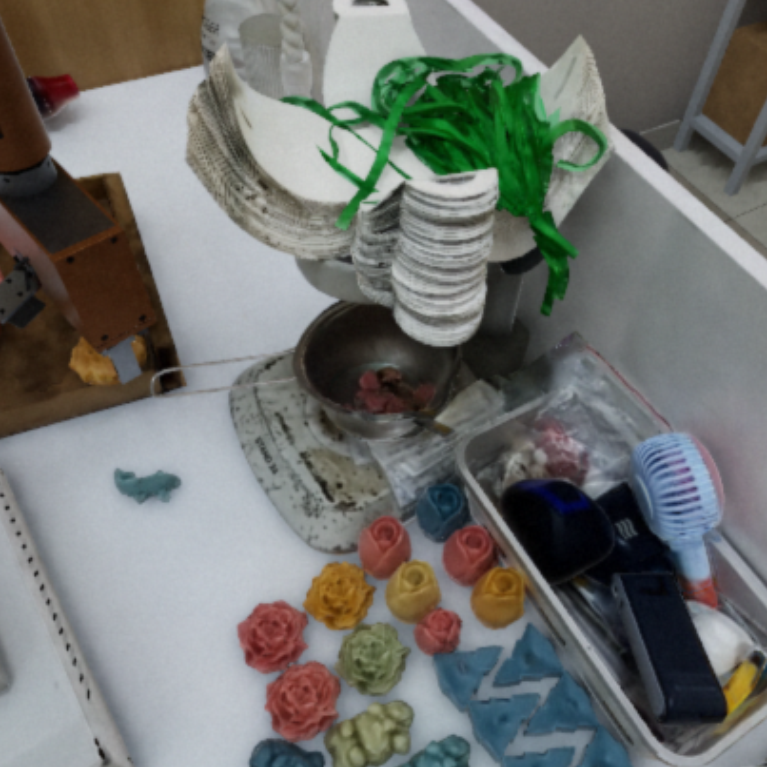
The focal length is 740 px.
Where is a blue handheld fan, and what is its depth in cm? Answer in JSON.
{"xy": [680, 467], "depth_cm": 46.7}
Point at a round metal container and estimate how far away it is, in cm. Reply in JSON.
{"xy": [364, 364], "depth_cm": 62.5}
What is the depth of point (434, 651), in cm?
50.2
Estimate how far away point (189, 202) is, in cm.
76.6
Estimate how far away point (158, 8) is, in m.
0.838
